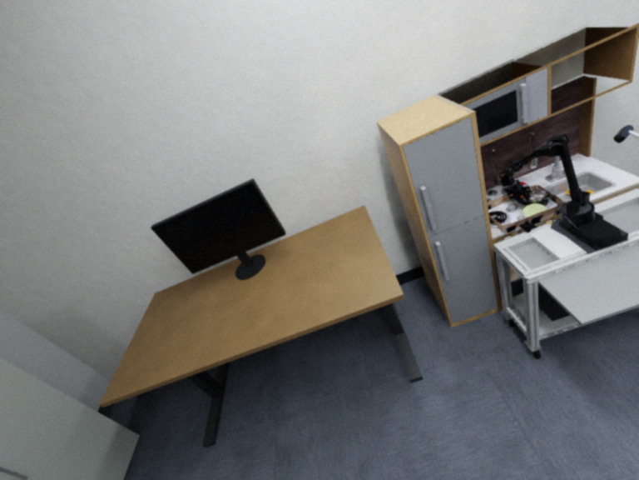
Which is more close to camera, the freezer door @ x=446, y=164 or the fridge door @ x=473, y=272?
freezer door
Camera-to-microwave door @ x=511, y=111 range (m)? A rough figure will do. Leave out the unit.
1.3
Okay, pixel x=234, y=7 versus pixel x=294, y=120: which one's closer to the camera?
pixel x=234, y=7
Tell me: pixel x=507, y=254 or pixel x=555, y=152, which is nearer the camera?
pixel x=555, y=152
distance from camera to pixel x=298, y=283 (m)? A rough figure will do. Leave out the unit.
1.5
Compute the depth of pixel x=409, y=376 in camera coordinates. In m, please. A rough figure will do. Leave out the unit.
1.7
How far is pixel x=342, y=49 from where the picture was taken (m)? A rough figure will do. Leave out the unit.
1.4
